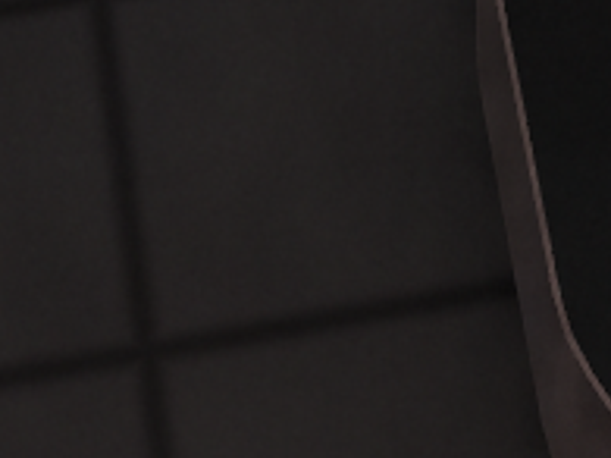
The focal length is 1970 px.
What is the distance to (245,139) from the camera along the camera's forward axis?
119.8 cm

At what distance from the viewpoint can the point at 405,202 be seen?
1.174m

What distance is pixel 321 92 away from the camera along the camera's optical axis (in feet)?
3.958

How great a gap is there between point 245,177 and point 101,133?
0.308 feet

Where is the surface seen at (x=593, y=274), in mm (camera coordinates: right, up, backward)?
(128, -20, -872)

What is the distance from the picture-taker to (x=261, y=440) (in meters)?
1.125

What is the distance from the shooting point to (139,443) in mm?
1130

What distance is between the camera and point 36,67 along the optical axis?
1229 mm

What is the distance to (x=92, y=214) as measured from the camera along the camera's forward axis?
1187mm

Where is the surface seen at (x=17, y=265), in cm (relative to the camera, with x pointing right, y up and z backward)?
(-16.9, -2.1, -117.9)

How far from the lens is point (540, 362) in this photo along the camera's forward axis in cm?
99.3

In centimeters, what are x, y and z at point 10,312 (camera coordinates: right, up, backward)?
(-17.1, -4.8, -116.8)

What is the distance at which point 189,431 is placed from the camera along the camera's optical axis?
3.709ft
